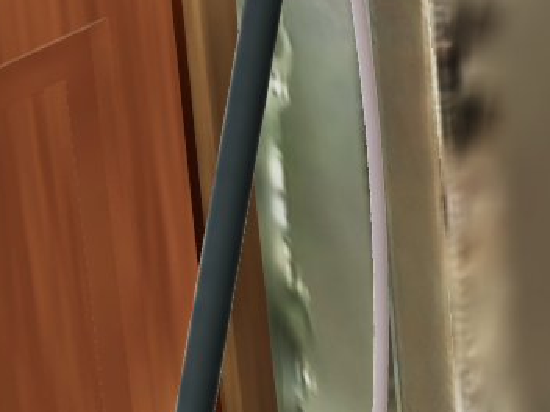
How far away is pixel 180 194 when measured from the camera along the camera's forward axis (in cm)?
262.5

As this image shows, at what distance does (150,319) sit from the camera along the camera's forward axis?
2.662m

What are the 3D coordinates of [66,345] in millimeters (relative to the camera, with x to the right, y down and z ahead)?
(-129, 87, 2630)

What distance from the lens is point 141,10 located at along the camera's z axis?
8.304ft

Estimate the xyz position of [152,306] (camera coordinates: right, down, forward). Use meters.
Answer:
(-0.077, 0.063, 2.658)

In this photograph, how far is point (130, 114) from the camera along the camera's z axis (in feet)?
8.421

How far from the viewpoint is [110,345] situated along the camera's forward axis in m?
2.662

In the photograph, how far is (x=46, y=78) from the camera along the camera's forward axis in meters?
2.518

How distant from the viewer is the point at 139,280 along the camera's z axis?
2640 millimetres

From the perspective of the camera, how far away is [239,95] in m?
1.720

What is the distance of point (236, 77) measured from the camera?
5.651 feet
